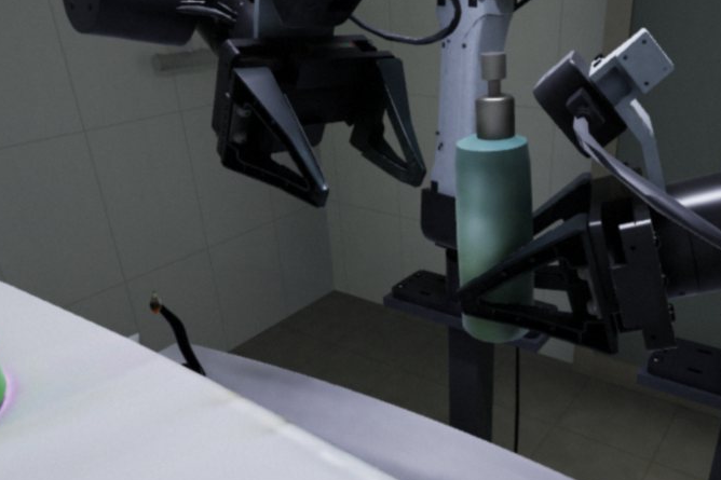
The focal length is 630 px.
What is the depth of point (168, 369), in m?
0.257
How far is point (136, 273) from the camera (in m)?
1.943
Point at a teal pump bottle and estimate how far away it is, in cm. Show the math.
Pixel: (497, 208)
Edge pixels: (491, 140), (496, 265)
Size in the image = sqrt((496 - 491)^2 + (265 - 140)^2) = 125 px
Physical size: about 6.2 cm
Distance = focal length * physical size / size in the image = 630 * 6.2 / 125 = 31.2 cm
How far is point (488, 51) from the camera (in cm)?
61.0
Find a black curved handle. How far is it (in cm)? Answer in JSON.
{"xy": [187, 355], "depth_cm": 80.0}
